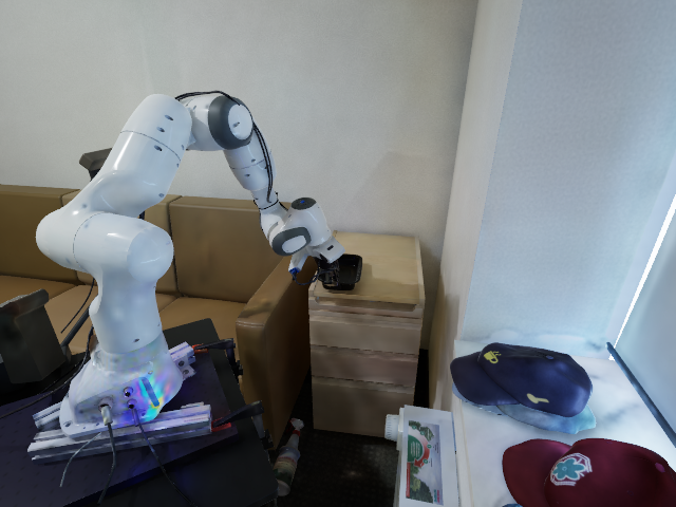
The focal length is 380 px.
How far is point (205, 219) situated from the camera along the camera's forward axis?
1749 mm

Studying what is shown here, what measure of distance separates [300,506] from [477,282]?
1061 mm

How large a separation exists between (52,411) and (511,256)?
102.8cm

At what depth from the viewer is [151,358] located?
73.3 cm

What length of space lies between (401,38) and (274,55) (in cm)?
50.8

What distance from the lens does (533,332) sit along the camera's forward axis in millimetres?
959

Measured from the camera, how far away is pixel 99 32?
1.642 metres

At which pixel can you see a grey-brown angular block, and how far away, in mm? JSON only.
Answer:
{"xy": [25, 362], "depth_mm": 765}

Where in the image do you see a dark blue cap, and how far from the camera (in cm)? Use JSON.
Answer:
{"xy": [536, 374], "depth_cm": 76.1}

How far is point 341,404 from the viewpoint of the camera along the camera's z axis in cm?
149.9

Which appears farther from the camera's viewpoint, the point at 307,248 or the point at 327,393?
the point at 327,393

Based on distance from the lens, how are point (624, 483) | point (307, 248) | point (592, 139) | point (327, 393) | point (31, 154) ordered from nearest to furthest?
point (624, 483) → point (592, 139) → point (307, 248) → point (327, 393) → point (31, 154)

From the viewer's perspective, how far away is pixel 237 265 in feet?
5.838

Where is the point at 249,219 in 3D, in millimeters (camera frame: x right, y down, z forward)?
(-393, -153, 1711)

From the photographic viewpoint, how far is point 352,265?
1485 mm

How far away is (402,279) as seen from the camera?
139.5 cm

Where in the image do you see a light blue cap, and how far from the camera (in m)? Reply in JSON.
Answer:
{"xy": [559, 424], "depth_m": 0.740}

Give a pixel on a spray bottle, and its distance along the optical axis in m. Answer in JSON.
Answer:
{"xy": [288, 463], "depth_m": 1.447}

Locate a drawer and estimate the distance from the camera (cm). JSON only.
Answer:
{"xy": [344, 402], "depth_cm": 149.4}

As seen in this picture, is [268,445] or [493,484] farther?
[268,445]

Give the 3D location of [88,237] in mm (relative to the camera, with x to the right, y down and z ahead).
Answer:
(-394, -26, 605)

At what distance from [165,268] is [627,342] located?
987mm
